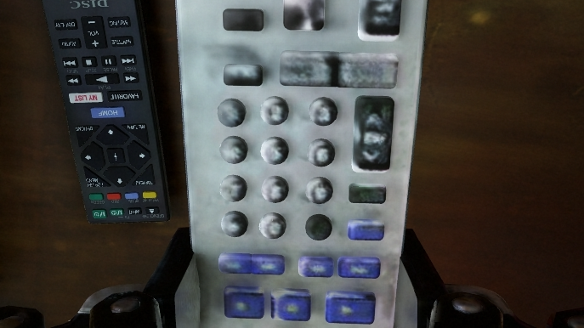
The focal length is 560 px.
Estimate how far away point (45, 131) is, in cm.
30.1
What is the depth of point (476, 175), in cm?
30.3
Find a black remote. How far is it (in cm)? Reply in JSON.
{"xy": [102, 84], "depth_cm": 27.1}
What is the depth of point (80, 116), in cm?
27.8
